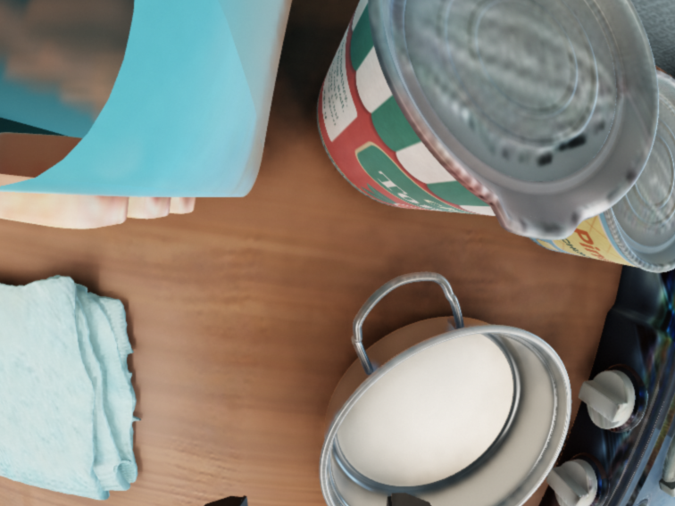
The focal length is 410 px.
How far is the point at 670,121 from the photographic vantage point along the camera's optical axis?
104 millimetres

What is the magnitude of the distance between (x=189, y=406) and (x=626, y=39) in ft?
0.593

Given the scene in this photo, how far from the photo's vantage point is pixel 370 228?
14.5 centimetres

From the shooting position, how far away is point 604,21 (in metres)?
0.068

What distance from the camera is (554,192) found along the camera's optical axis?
7.1 centimetres

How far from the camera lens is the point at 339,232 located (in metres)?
0.144

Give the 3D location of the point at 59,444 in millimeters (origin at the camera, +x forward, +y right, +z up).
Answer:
(128, -114, -80)

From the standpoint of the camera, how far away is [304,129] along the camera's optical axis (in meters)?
0.137

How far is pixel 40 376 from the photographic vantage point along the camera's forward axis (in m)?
0.125

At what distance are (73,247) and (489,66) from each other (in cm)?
14.5

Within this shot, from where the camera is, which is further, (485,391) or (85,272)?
(485,391)

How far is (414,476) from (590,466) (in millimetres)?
85

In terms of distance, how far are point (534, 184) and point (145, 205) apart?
6.9 centimetres

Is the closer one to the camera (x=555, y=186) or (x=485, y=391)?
(x=555, y=186)

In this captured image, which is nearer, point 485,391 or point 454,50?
point 454,50

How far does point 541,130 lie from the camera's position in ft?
0.227

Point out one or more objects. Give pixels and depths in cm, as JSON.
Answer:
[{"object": "silver metal bowl", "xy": [484, 451], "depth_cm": 16.6}, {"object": "light blue napkin", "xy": [67, 412], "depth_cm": 12.7}]

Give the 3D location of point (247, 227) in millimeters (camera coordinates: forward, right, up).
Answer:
(139, -31, 9)
